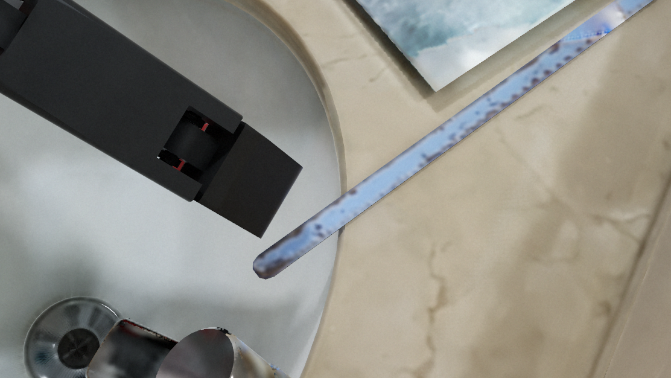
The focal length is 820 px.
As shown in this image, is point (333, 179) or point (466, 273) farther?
point (333, 179)

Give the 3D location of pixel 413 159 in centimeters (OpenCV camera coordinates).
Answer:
(4.0, -1.5, 42.0)

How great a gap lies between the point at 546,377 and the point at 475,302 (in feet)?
0.156

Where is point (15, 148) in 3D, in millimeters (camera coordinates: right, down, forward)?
(-204, -26, 527)

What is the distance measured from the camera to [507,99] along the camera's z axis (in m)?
0.436

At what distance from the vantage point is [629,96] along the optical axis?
442 mm

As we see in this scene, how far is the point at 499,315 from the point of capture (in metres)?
0.394

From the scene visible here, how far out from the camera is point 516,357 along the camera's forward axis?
15.24 inches

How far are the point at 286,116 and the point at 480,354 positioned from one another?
19.4cm

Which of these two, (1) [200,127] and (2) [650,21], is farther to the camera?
(2) [650,21]

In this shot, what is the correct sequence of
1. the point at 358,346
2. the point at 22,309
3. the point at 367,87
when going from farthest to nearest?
1. the point at 22,309
2. the point at 367,87
3. the point at 358,346

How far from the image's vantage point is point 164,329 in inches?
20.66

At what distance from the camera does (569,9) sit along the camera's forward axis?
0.461m

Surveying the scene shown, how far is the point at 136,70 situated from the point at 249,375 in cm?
12.1

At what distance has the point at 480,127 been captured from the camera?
1.414 feet

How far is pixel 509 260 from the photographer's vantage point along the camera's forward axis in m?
0.405

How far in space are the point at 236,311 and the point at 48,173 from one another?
6.07 inches
